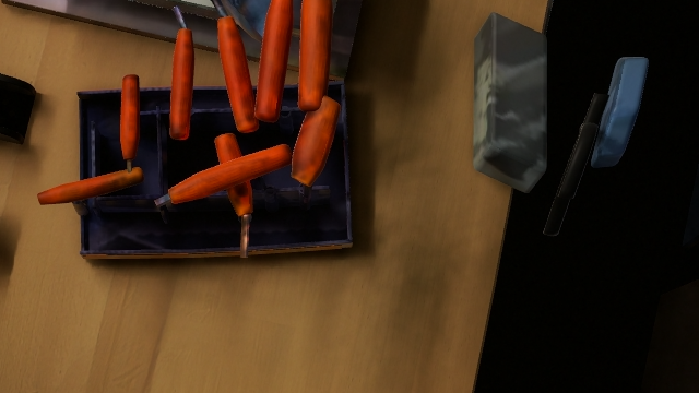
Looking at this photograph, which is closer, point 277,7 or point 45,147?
point 277,7

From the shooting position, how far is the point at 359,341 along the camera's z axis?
176.7cm

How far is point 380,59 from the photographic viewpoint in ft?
5.90

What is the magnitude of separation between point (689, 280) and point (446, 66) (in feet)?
3.31

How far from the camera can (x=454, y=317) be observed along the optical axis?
69.74 inches

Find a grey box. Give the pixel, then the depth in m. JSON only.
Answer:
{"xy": [500, 67], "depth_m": 1.759}

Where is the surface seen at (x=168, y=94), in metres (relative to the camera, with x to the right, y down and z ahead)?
(-0.142, -0.080, 1.778)

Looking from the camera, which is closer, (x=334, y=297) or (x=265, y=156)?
(x=265, y=156)

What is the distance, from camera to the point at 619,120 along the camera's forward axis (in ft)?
5.72

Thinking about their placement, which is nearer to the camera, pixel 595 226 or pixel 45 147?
pixel 45 147

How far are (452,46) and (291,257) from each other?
212mm

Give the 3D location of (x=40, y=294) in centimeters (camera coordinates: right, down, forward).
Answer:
(-24.1, 7.6, 176.6)

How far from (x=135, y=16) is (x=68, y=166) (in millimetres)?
130

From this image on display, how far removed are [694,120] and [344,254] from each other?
3.522 ft

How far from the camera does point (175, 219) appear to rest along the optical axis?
1771 millimetres

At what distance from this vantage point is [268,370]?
1762 millimetres

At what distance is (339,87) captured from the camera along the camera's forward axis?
1779mm

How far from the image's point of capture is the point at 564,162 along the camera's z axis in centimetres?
274.1
